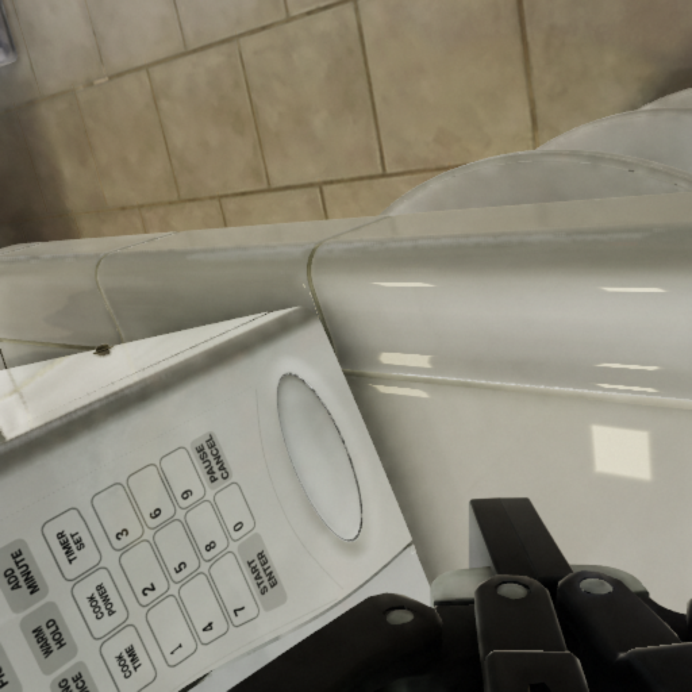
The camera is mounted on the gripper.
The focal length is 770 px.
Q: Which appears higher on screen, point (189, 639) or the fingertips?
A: the fingertips
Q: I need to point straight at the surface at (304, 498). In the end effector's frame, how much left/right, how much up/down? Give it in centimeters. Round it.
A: left 5cm, down 3cm
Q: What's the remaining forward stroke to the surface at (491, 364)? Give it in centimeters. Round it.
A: approx. 11cm
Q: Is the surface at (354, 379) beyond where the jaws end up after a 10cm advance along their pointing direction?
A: yes
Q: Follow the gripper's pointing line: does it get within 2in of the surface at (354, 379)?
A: yes
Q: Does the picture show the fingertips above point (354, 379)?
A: no
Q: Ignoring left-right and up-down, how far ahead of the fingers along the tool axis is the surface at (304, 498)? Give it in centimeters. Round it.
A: approx. 10cm
